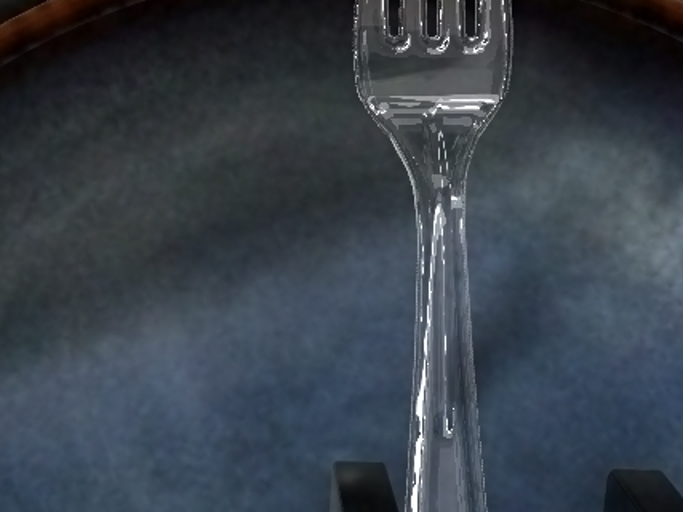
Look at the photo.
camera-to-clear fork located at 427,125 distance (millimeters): 210
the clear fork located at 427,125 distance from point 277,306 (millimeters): 39
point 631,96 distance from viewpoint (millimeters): 222
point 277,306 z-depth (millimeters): 209
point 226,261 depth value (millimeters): 212
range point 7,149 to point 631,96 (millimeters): 108
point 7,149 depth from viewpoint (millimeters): 211
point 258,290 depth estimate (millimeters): 210
